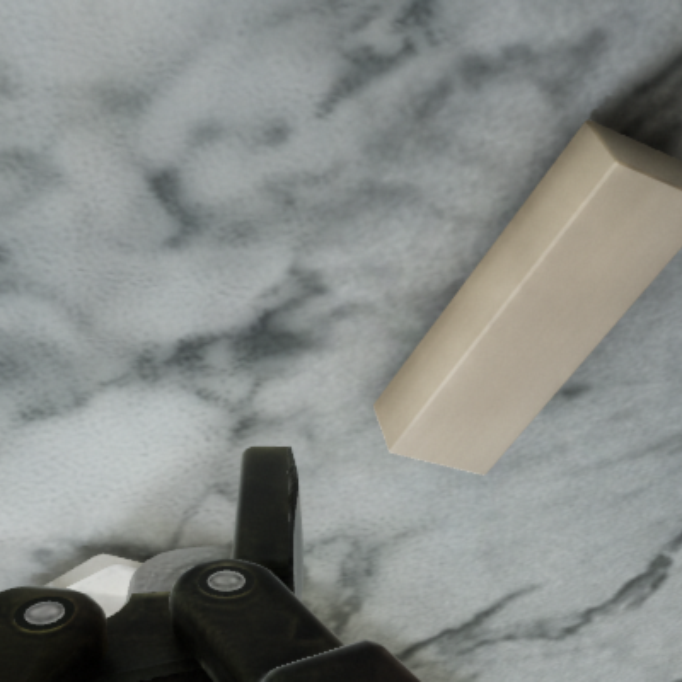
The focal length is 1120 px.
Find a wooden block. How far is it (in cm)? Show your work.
Pixel: (554, 299)
Edges: (427, 461), (660, 151)
Size in pixels = sqrt((660 - 427)**2 + (461 - 151)**2) = 388 px
True size ~ 7.6 cm
Depth = focal length * true size / size in pixels = 1120 * 7.6 / 388 = 21.9 cm
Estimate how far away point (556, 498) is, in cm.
27.4
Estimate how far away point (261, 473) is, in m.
0.151
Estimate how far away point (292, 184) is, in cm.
19.7
